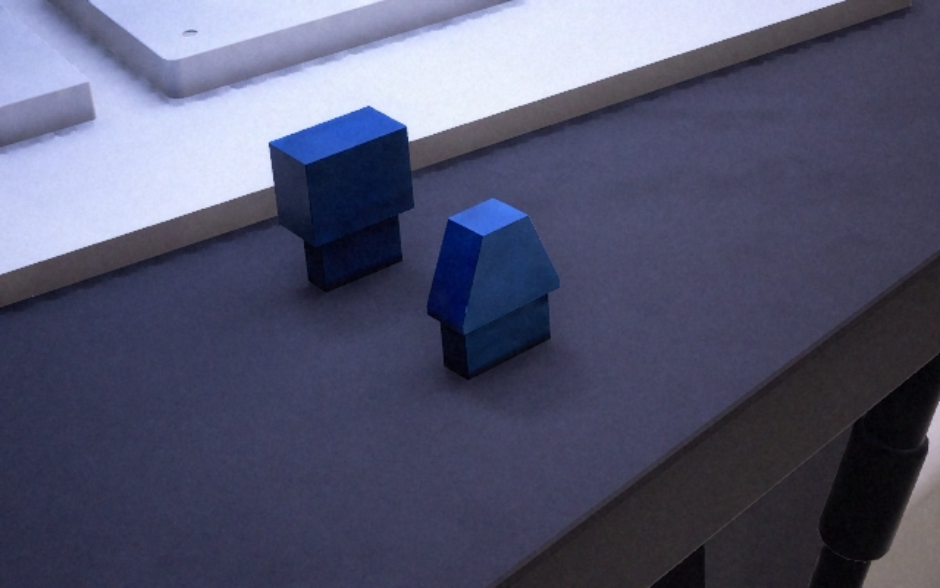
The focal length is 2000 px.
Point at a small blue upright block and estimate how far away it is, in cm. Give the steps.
Pixel: (508, 307)
Endpoints: (428, 314), (547, 254)
Apparent size = sqrt((547 - 428)**2 + (314 - 254)**2) = 133 px
Real size ~ 2.2 cm
Depth = focal length * real size / apparent size = 2000 * 2.2 / 133 = 33.1 cm
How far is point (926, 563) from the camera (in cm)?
122.0
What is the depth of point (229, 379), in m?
0.330
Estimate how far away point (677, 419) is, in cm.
31.1
